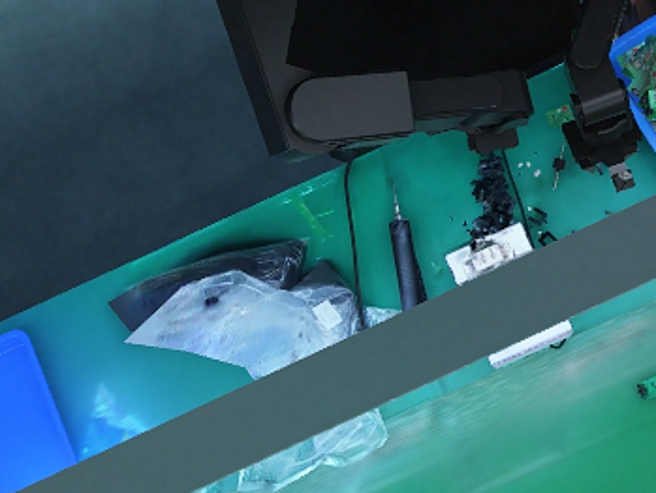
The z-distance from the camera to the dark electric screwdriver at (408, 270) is 5.4 feet.
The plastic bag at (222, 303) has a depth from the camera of 5.3 feet.
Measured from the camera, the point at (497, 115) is 4.7 feet away.
